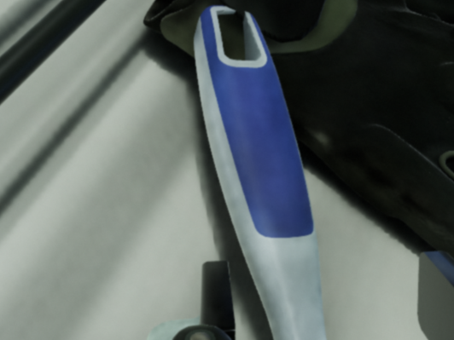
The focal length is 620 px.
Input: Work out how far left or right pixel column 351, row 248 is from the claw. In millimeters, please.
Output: Roughly 19 millimeters right.
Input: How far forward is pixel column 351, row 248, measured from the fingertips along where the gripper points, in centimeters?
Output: It's 4.2 centimeters.
